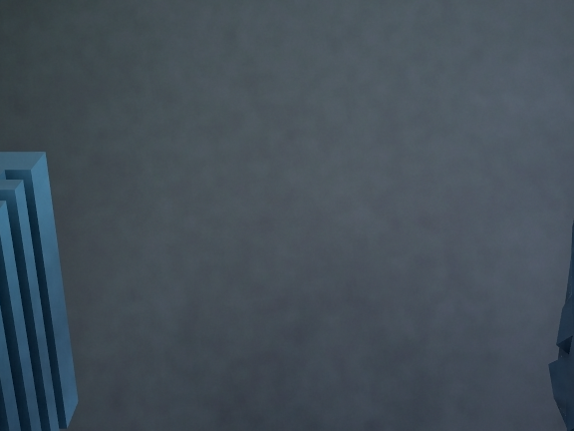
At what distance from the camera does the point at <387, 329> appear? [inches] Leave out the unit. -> 6.2
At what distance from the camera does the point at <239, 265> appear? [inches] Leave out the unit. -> 6.4
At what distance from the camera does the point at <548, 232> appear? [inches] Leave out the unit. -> 6.3
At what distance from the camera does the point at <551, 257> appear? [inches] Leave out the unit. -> 6.2
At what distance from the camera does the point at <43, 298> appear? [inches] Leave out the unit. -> 2.8
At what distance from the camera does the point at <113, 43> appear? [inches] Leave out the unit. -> 6.7
